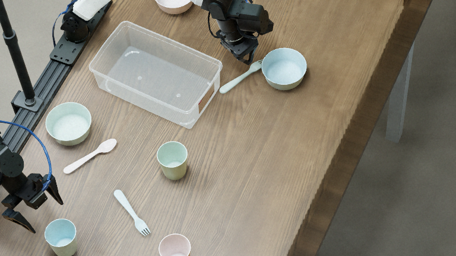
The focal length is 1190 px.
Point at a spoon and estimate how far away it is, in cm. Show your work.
Location: (108, 144)
Edge pixels: (63, 170), (116, 141)
Apparent size = sqrt((116 - 63)^2 + (170 - 141)^2) = 60 px
Real size ≈ 15.5 cm
Distance from the camera = focal length * real size / apparent size = 1190 * 15.5 / 60 = 307.4 cm
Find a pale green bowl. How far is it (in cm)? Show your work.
Location: (75, 125)
Edge pixels: (54, 107), (85, 138)
Apparent size = sqrt((85 - 54)^2 + (138 - 107)^2) = 44 px
Real size ≈ 11.8 cm
Distance from the camera = focal length * real size / apparent size = 1190 * 11.8 / 44 = 319.1 cm
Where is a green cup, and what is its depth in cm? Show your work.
Location: (174, 152)
Edge pixels: (170, 179), (173, 141)
Apparent size = sqrt((173 - 170)^2 + (179 - 141)^2) = 38 px
Real size ≈ 10.0 cm
Distance from the camera = focal length * real size / apparent size = 1190 * 10.0 / 38 = 313.2 cm
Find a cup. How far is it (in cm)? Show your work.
Location: (58, 230)
Edge pixels: (45, 237), (76, 237)
Apparent size = 76 - 45 = 31 px
Real size ≈ 7.8 cm
Distance from the camera = focal length * real size / apparent size = 1190 * 7.8 / 31 = 299.4 cm
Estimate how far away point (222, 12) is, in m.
2.878
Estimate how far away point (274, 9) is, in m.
3.291
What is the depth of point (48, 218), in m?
2.972
